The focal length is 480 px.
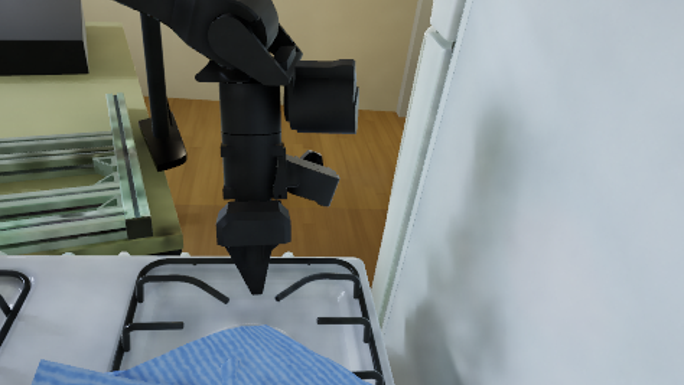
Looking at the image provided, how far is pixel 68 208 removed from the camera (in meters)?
0.79

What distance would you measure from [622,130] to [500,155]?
147mm

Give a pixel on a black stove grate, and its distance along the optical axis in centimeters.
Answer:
(130, 326), 40.2 centimeters

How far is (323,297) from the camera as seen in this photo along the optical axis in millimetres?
556

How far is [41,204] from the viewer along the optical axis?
2.495 feet

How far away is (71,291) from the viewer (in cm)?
48.6

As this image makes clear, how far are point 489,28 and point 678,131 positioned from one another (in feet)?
0.82

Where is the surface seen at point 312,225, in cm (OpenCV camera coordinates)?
(-13.5, 15.3, 219.6)

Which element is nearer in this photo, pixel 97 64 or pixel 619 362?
pixel 619 362

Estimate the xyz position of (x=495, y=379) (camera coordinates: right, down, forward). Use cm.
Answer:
(13.7, 16.7, 42.3)

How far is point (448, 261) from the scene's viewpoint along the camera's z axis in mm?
539

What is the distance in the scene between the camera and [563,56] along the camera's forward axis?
34.8cm

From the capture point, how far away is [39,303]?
46.9 centimetres

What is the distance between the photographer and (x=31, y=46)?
1204 mm

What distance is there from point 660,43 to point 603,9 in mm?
58

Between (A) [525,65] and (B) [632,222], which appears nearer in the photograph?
(B) [632,222]

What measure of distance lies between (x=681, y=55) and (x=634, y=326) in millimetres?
149

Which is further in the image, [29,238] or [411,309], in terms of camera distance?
[29,238]
